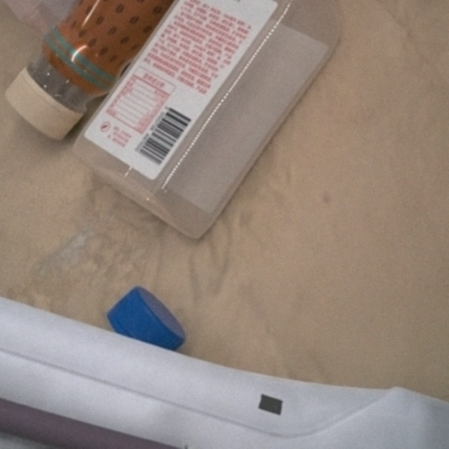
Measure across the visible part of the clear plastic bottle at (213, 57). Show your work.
True size ≈ 7.1 cm
Edge pixels: (160, 20), (290, 111)
Size in the image = sqrt((290 - 160)^2 + (111 - 20)^2) = 159 px
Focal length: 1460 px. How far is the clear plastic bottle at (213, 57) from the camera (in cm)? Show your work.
Distance from the camera = focal length * true size / size in the image = 1460 * 7.1 / 159 = 65.2 cm
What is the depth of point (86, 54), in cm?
67.5
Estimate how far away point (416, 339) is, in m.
0.548
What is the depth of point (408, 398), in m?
0.332
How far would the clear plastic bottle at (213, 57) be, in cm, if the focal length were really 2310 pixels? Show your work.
Distance from the camera = focal length * true size / size in the image = 2310 * 7.1 / 159 = 103.2 cm
